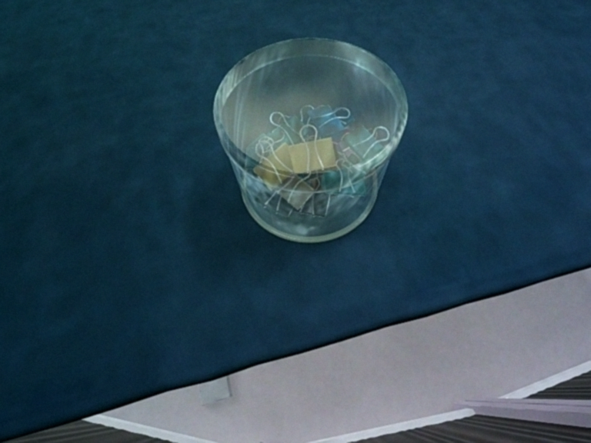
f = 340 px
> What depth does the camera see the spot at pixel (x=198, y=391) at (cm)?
Around 79.1 centimeters
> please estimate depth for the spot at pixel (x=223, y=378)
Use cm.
Around 79.9 centimeters
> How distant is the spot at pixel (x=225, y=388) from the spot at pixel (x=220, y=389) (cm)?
Around 1.3 centimeters
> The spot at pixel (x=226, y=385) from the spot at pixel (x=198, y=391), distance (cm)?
Around 6.6 centimeters
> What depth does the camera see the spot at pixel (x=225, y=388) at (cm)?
Around 79.0 centimeters
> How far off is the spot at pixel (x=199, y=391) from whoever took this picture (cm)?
Around 78.9 centimeters
